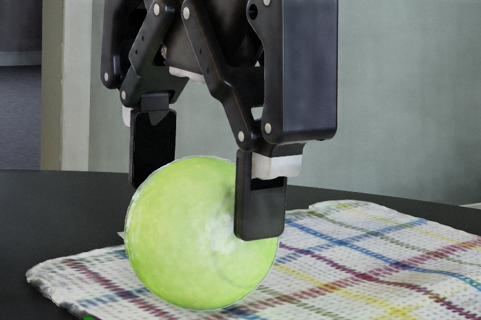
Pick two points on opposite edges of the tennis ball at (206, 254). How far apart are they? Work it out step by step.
True size ≈ 6.7 cm
Edge pixels: (155, 170), (236, 303)
Size in the image = √((236 - 155)² + (303 - 170)²) = 156 px
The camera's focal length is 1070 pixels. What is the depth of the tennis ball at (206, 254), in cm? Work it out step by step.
Distance = focal length × true size / size in the image = 1070 × 6.7 / 156 = 46.0 cm
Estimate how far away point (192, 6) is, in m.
0.432
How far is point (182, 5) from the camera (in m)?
0.438
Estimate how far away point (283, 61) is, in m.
0.392
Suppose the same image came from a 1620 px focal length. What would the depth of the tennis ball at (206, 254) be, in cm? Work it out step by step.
Distance = focal length × true size / size in the image = 1620 × 6.7 / 156 = 69.6 cm
